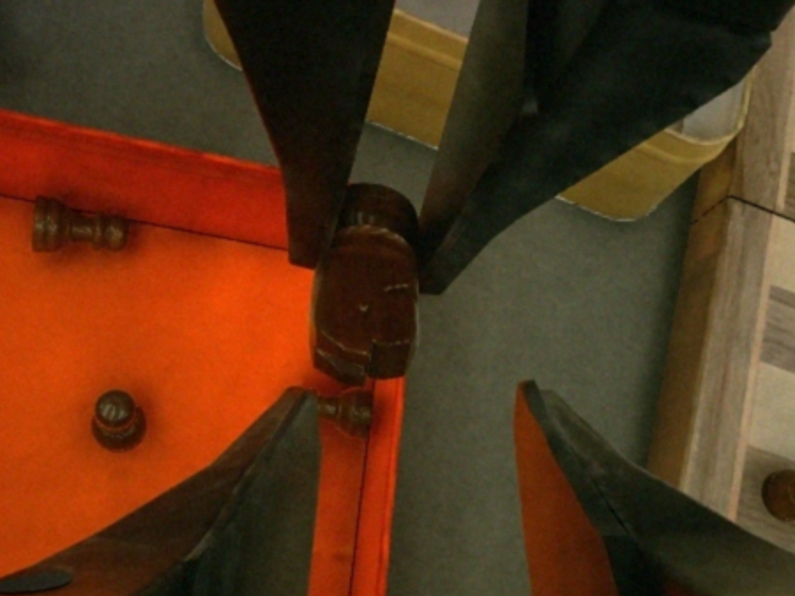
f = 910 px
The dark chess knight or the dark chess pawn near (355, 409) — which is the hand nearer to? dark chess knight
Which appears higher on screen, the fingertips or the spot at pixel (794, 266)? the spot at pixel (794, 266)
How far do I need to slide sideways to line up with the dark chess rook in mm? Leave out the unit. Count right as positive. 113
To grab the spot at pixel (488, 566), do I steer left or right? right
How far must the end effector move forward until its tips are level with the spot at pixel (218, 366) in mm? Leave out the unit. 87
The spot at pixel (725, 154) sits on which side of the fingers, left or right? right
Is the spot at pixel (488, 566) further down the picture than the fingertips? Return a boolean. true
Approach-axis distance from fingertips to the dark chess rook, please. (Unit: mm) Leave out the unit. 55
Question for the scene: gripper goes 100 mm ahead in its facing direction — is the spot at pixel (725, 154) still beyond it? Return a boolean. true
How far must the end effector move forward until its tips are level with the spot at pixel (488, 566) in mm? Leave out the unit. 39
